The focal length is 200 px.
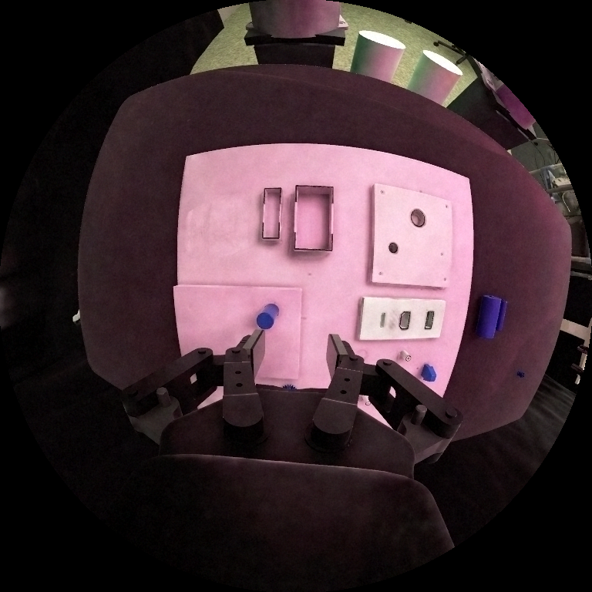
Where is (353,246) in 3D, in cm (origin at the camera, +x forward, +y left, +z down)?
(20.8, -6.1, -5.3)

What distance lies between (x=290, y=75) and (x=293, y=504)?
1.228 feet

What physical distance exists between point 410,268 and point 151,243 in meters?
0.324

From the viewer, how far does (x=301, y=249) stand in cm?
19.2

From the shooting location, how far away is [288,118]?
18.8 cm

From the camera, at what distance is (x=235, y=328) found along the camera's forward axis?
0.704 feet

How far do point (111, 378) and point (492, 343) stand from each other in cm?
71.6

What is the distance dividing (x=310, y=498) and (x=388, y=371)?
0.291ft

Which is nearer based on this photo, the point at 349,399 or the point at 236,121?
the point at 349,399

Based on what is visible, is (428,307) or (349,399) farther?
(428,307)

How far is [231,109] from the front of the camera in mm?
185

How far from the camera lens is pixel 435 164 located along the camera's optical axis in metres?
0.188

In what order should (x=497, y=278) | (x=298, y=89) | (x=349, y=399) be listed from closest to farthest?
(x=349, y=399)
(x=298, y=89)
(x=497, y=278)

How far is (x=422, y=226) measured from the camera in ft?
0.630

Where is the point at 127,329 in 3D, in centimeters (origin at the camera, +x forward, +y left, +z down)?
(24.7, 26.9, 5.4)

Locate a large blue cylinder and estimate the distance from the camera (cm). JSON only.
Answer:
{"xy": [489, 329], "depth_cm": 19.4}

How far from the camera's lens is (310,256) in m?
0.212

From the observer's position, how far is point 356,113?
0.596 feet
